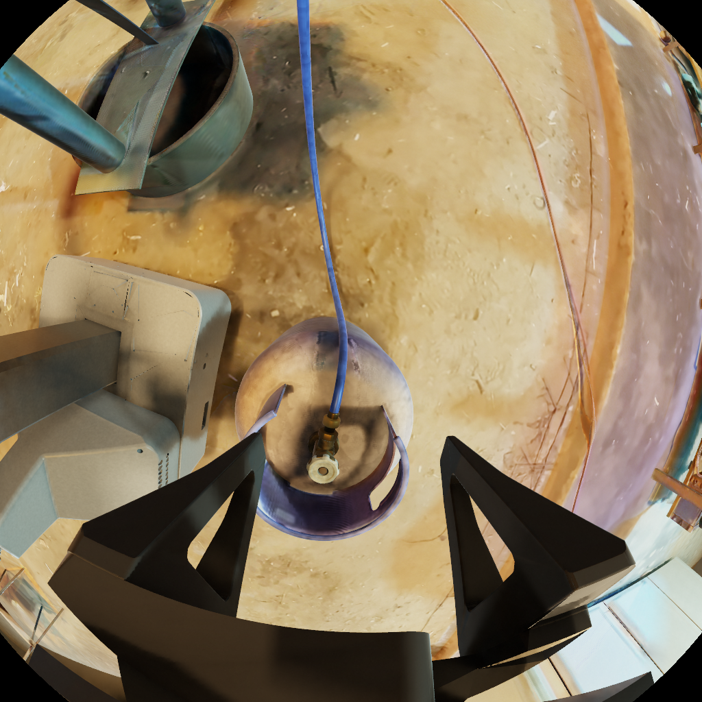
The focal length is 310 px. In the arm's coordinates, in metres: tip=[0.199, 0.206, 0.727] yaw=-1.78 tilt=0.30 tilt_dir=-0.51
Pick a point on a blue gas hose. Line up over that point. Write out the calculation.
Blue gas hose: pixel (303, 43)
Where the gripper would land: (333, 314)
Offset right in the image ≈ -0.052 m
Offset up in the image ≈ 0.340 m
Image right, in the arm's axes = (cos(yaw), sin(yaw)) = (cos(-1.78), sin(-1.78)) = (-0.208, -0.978)
Image up, in the arm's axes = (-sin(yaw), cos(yaw)) = (0.978, -0.208)
Move = offset right × image right + offset up × image up = -0.052 × (-0.208, -0.978) + 0.340 × (0.978, -0.208) = (0.343, -0.020) m
Target = tip + move = (0.199, 0.206) + (0.343, -0.020) = (0.542, 0.186) m
Distance to move = √(0.343² + (-0.020)²) = 0.344 m
Lined up already (within 0.02 m)? 0.344 ≥ 0.02, so no
